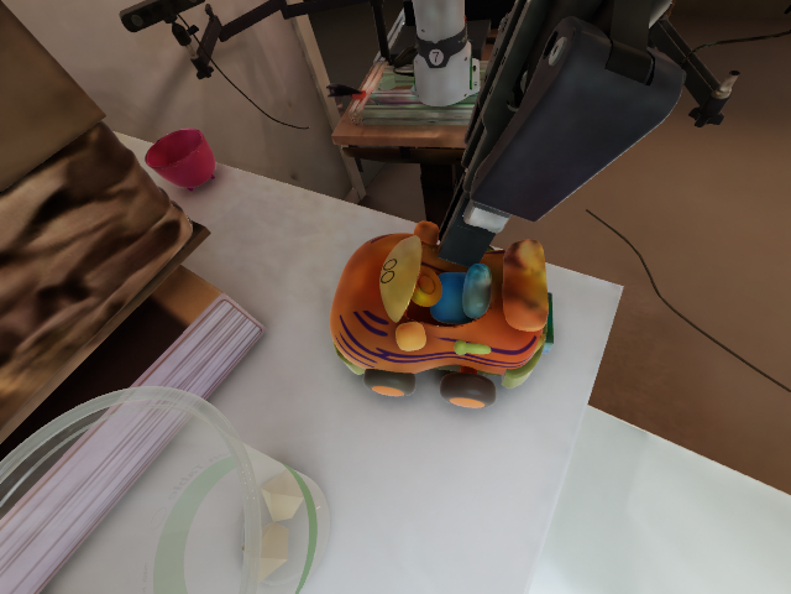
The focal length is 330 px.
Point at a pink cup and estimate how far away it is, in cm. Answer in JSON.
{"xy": [193, 167], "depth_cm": 31.0}
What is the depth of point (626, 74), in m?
0.070
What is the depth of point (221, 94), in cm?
104.3
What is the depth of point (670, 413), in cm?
110.2
